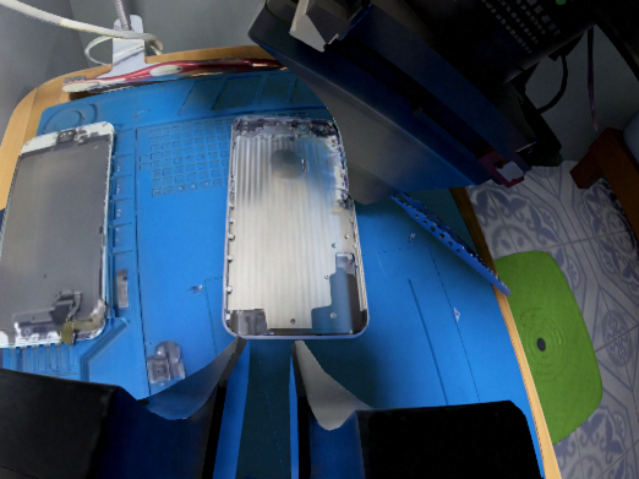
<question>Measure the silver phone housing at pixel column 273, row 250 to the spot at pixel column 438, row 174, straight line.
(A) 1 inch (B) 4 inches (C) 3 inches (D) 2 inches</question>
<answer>(B) 4 inches</answer>
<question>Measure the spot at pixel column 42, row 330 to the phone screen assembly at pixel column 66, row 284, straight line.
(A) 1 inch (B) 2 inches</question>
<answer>(A) 1 inch</answer>
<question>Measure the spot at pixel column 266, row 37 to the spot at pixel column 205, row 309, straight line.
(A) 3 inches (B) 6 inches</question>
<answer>(B) 6 inches</answer>
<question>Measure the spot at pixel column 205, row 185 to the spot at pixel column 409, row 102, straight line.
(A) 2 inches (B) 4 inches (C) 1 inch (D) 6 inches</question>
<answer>(D) 6 inches</answer>
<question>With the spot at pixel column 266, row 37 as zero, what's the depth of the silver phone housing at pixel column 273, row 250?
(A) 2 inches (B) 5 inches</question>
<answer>(B) 5 inches</answer>
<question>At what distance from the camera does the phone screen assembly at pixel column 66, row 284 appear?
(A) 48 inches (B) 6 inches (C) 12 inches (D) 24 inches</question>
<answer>(B) 6 inches</answer>
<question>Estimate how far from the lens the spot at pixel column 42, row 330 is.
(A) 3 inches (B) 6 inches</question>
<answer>(B) 6 inches</answer>
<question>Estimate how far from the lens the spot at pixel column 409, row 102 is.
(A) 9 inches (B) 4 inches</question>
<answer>(B) 4 inches</answer>
